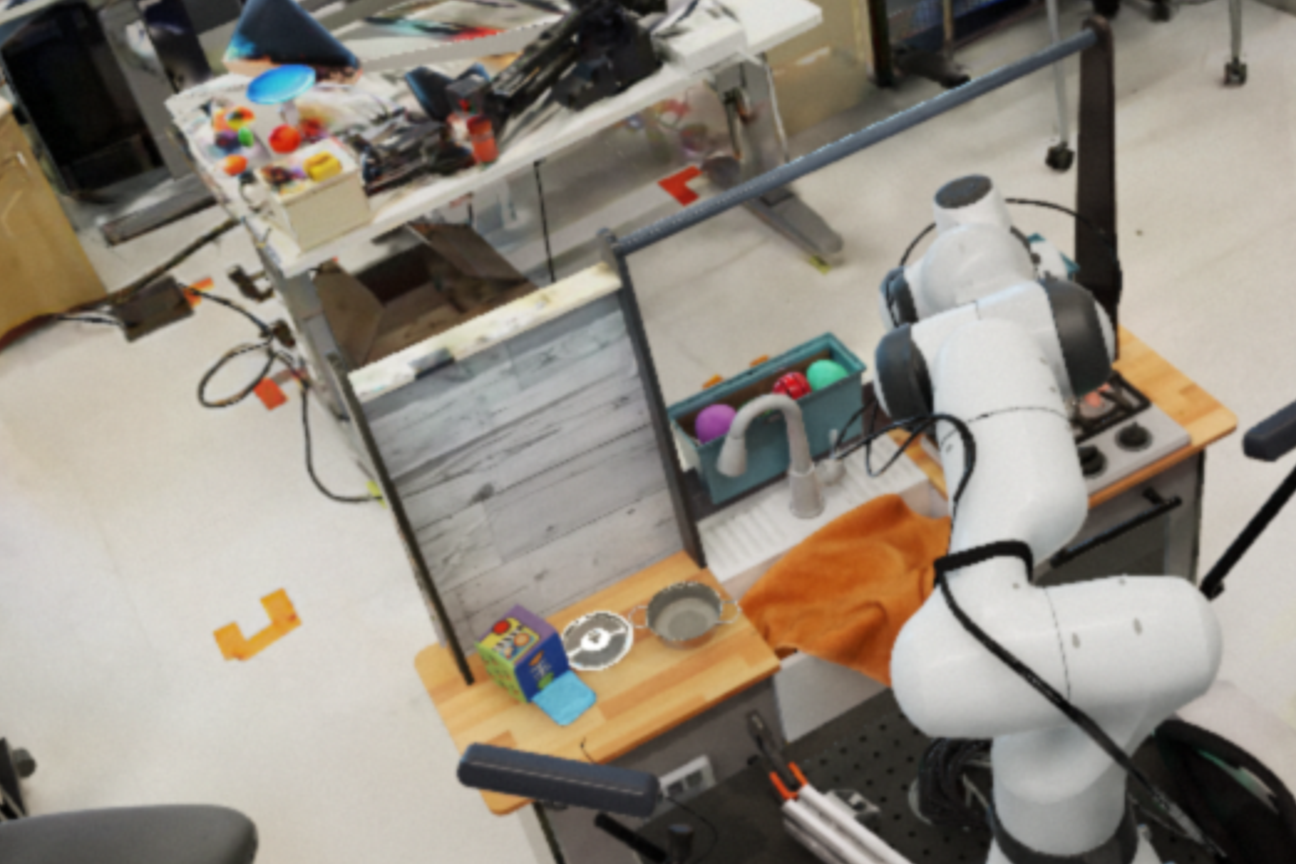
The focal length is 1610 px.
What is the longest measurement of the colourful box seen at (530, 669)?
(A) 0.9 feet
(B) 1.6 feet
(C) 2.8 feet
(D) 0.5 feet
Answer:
(D)
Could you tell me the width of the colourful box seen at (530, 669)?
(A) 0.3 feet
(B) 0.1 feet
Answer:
(A)
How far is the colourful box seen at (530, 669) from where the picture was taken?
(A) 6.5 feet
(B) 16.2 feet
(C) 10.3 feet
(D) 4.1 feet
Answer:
(A)
